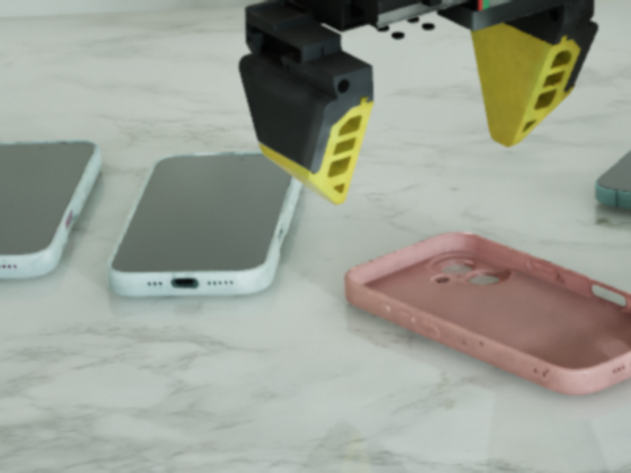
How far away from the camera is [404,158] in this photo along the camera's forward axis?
4.411 ft

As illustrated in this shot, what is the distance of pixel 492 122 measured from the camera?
1.202 m

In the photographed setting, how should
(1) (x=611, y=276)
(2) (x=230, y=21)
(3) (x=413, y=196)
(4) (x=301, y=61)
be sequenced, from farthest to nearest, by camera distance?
(2) (x=230, y=21) > (3) (x=413, y=196) > (1) (x=611, y=276) > (4) (x=301, y=61)

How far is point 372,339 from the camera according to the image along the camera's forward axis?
1143 millimetres

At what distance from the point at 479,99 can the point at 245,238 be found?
0.236m

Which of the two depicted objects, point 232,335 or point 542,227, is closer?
point 232,335

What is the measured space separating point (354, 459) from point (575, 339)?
0.429 ft

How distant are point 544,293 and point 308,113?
0.143m

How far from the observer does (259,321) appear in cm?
116.9

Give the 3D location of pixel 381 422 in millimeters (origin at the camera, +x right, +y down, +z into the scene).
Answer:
(26, 73, 1069)

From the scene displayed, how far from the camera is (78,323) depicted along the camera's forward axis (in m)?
1.179

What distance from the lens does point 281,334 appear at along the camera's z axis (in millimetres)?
1154

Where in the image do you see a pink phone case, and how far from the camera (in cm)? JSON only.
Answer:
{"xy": [506, 319], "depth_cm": 114.5}

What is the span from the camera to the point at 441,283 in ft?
3.889

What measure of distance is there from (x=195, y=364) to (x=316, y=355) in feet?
0.166

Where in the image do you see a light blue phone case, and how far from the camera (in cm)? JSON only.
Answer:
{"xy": [249, 283], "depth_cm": 119.4}

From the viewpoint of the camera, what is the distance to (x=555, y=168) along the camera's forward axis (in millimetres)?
1317

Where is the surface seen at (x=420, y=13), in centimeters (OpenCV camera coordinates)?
(4.2, -9.1, 110.5)

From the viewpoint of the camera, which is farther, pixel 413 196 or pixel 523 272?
pixel 413 196
